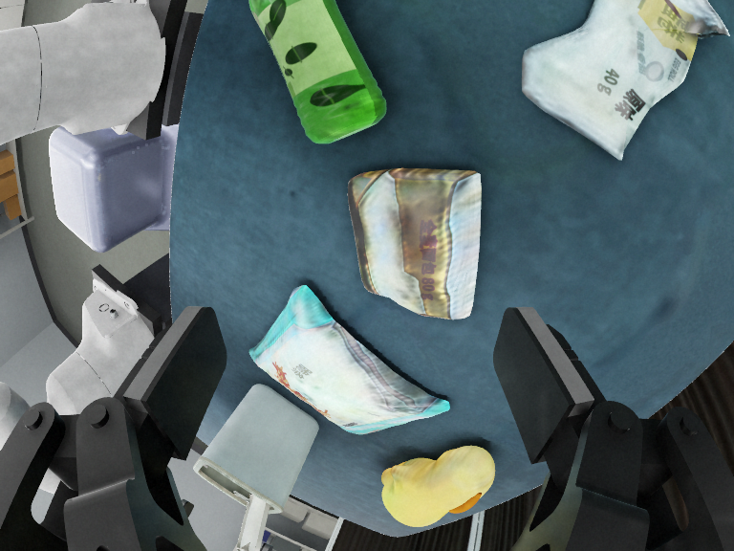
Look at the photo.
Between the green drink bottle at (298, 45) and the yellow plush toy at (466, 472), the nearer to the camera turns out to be the green drink bottle.
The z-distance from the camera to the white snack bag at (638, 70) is 145 millimetres.
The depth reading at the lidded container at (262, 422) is 438 millimetres.
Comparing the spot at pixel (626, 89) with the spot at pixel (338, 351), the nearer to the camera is the spot at pixel (626, 89).
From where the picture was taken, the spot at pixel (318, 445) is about 549 millimetres away.
